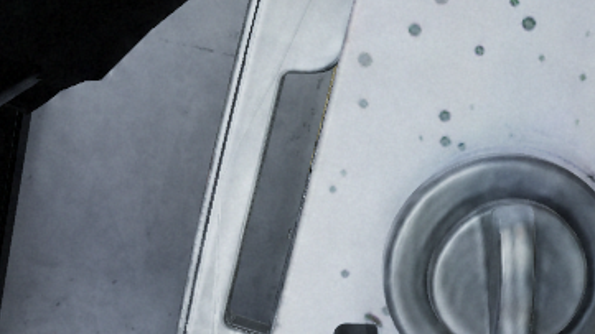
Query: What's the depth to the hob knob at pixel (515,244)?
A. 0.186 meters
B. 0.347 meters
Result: A. 0.186 meters
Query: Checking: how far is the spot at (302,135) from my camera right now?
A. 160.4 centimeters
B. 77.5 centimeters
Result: B. 77.5 centimeters
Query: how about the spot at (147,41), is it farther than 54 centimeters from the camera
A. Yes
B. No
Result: A. Yes
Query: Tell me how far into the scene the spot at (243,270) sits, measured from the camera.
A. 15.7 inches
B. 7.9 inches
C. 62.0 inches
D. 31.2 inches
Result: D. 31.2 inches
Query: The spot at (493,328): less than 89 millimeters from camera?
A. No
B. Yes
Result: A. No
